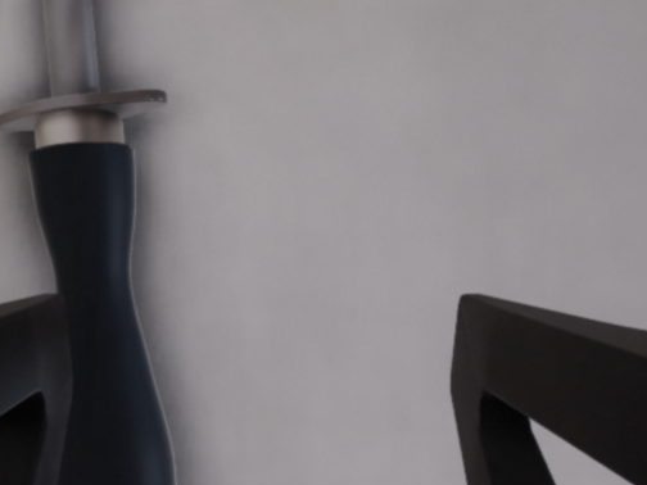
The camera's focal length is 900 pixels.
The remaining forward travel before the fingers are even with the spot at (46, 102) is 7.8 centimetres.
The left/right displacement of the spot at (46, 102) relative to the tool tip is 4.3 centimetres left.
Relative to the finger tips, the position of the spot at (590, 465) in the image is lower.
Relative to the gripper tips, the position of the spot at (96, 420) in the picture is lower.
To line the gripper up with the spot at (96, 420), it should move 3.2 centimetres left and 4.5 centimetres down.
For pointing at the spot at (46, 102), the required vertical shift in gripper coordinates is up.
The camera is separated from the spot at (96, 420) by 17.9 centimetres.
